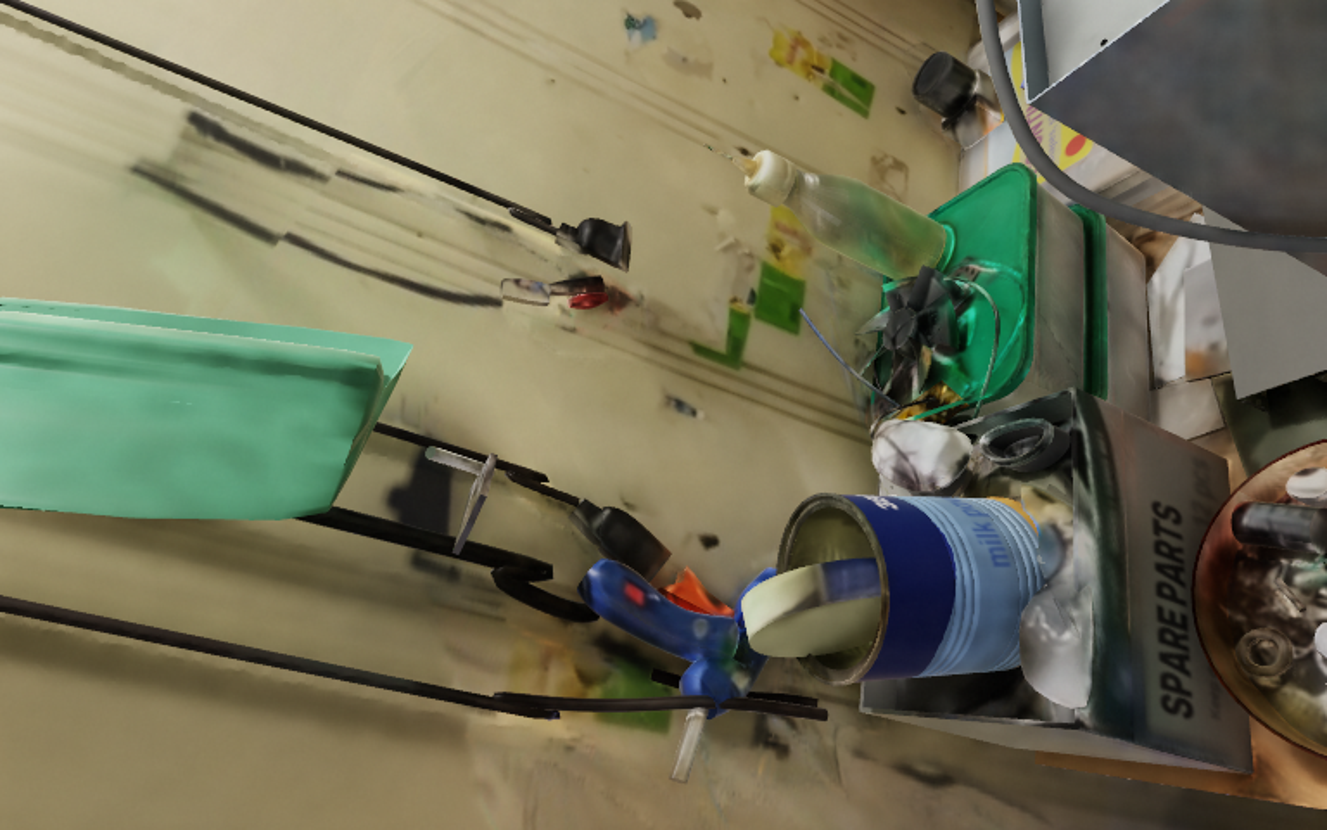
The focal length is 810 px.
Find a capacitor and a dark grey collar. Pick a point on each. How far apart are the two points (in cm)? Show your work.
Capacitor: at (1258, 531), depth ≈ 44.0 cm
Dark grey collar: at (1049, 446), depth ≈ 49.1 cm
Gap in the image plane ≈ 9.9 cm
Depth gap = 49.1 - 44.0 = 5.1 cm
Total distance = √(gap in the image plane² + depth gap²) = √(9.9² + 5.1²) = 11.1 cm
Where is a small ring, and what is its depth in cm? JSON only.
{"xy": [1244, 645], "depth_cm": 44.3}
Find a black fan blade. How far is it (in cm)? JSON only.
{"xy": [914, 306], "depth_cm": 60.4}
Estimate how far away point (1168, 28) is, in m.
0.263
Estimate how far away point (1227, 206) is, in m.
0.337
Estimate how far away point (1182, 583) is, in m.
0.468
